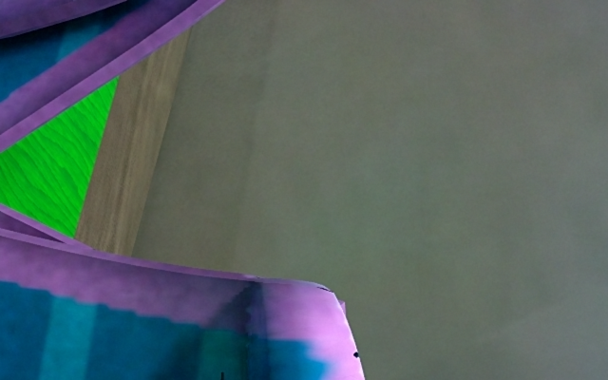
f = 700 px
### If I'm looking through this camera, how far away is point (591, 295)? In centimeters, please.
39.5 centimeters.

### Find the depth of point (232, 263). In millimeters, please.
451 millimeters.

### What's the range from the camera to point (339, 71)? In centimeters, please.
54.5 centimeters.

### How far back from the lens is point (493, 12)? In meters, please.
0.556 meters.

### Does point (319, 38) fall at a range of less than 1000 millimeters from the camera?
Yes.

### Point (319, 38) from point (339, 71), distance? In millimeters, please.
46 millimeters.

